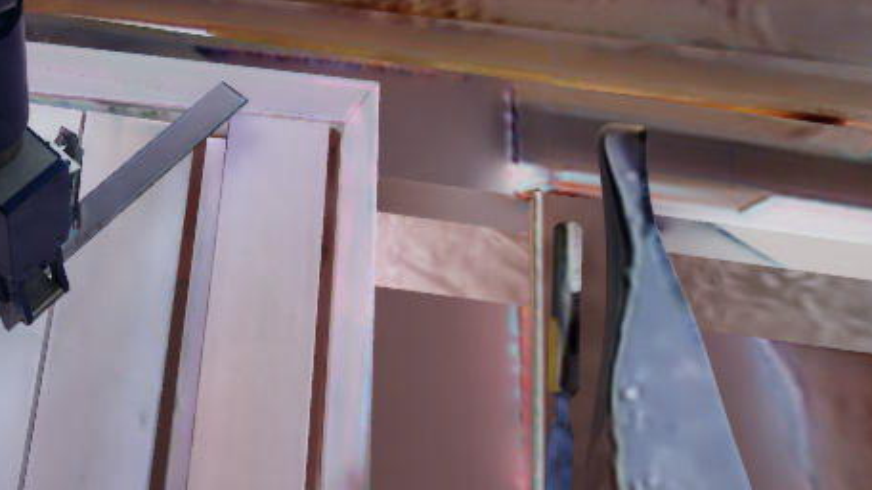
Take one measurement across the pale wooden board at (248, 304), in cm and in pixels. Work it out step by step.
Physical span ≈ 7.0 cm
Opposite edges: (206, 300), (317, 312)
Span in pixels = √((317 - 206)² + (312 - 300)²) = 112 px
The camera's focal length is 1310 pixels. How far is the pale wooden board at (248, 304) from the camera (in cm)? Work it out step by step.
Depth = focal length × physical span / span in pixels = 1310 × 7.0 / 112 = 81.9 cm
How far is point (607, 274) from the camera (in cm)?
97.5
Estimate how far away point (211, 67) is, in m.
0.935
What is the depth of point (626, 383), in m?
0.904
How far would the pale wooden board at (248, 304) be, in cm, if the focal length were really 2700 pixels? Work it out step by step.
Depth = focal length × physical span / span in pixels = 2700 × 7.0 / 112 = 168.8 cm
